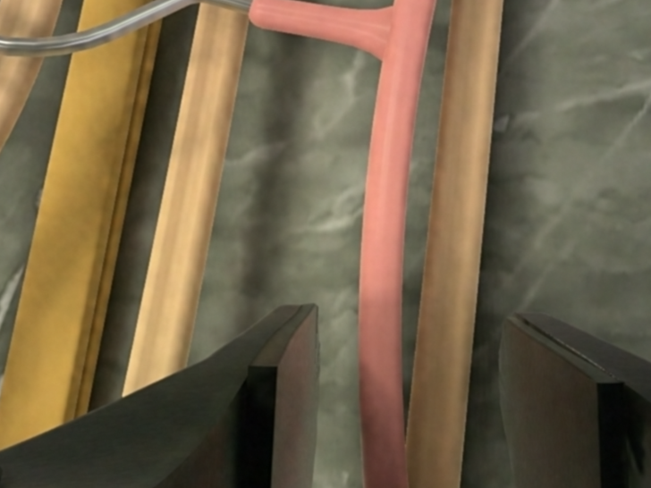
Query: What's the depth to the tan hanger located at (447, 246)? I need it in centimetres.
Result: 11.6 cm
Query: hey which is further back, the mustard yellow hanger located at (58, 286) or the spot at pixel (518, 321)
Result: the mustard yellow hanger located at (58, 286)
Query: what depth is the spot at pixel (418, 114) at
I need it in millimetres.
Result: 139 mm
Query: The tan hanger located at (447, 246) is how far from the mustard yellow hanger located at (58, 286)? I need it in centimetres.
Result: 7.1 cm
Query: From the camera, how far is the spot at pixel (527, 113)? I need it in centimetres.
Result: 13.4 cm
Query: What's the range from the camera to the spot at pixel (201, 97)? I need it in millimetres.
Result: 129 mm
